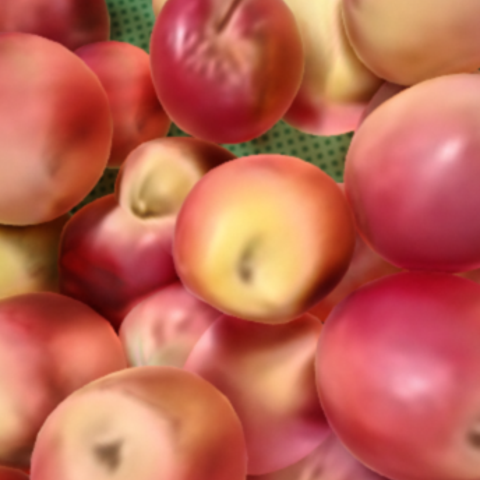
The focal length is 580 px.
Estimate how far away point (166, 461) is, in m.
0.167
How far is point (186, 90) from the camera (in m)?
0.236
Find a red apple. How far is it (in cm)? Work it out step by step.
Location: (25, 163)
Endpoints: (3, 223), (24, 33)
Size in pixels = √((24 - 3)² + (223 - 33)²) = 191 px
True size ≈ 7.6 cm
Distance from the camera = focal length × true size / size in pixels = 580 × 7.6 / 191 = 23.1 cm
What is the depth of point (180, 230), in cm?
21.4
